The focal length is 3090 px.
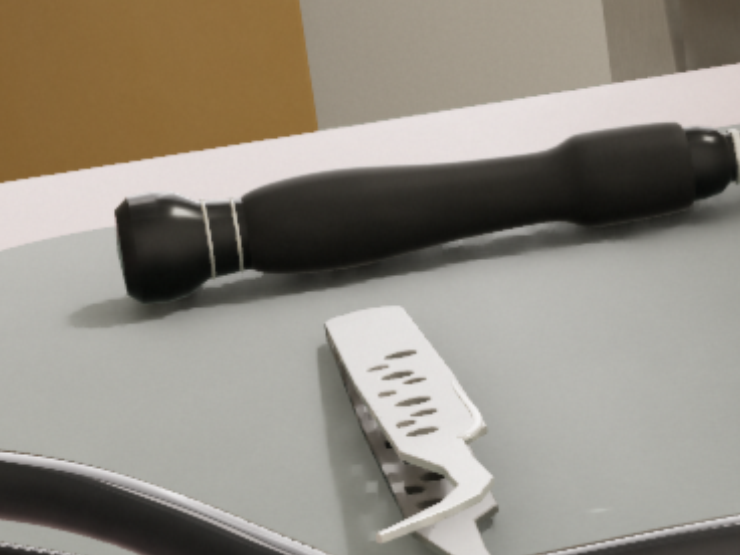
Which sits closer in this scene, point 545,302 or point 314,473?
point 314,473

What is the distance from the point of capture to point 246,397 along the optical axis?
381mm

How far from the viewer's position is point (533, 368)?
37.5 centimetres

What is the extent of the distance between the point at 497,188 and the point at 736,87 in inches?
3.89

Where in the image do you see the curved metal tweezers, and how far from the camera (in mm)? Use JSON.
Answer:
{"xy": [415, 455], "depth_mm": 314}

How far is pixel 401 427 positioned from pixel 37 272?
0.141 meters

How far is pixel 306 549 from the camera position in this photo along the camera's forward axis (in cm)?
20.5

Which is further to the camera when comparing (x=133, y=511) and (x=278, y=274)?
(x=278, y=274)

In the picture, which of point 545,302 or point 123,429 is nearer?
point 123,429

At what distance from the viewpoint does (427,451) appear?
31.4cm

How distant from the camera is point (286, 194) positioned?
1.402 feet

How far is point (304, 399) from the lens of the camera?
37.7 centimetres

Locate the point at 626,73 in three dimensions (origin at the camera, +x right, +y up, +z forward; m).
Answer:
(0.087, 0.069, 1.049)

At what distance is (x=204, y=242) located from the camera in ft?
1.397

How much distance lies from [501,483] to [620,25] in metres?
0.722

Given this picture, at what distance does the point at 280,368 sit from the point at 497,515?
0.235 feet

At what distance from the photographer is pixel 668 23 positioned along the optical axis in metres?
0.950

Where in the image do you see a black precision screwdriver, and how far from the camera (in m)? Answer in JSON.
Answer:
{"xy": [551, 183], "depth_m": 0.431}

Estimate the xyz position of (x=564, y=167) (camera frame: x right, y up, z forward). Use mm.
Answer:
(27, 15, 431)
